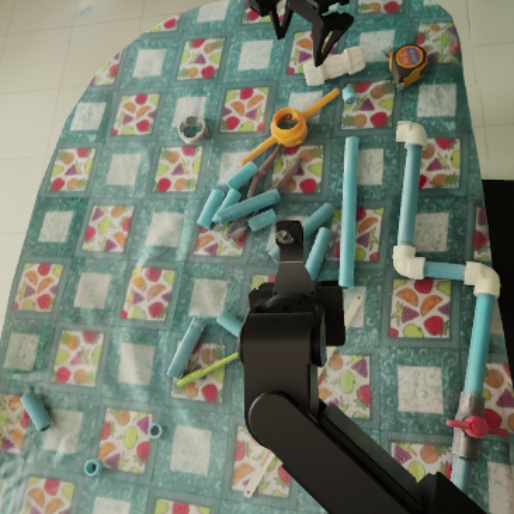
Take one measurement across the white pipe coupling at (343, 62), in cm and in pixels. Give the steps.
Physical size ≈ 10.2 cm
Opposite edges: (304, 75), (365, 56)
Size in pixels = √((365 − 304)² + (75 − 56)²) = 64 px
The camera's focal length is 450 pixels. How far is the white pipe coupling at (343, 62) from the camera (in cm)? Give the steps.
Distance from the camera = focal length × physical size / size in pixels = 450 × 10.2 / 64 = 71.7 cm
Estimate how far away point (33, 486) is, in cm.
66.7
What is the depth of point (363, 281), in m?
0.668
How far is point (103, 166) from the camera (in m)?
0.813
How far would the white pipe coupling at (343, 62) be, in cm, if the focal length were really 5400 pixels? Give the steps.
Distance from the camera = focal length × physical size / size in pixels = 5400 × 10.2 / 64 = 860.6 cm
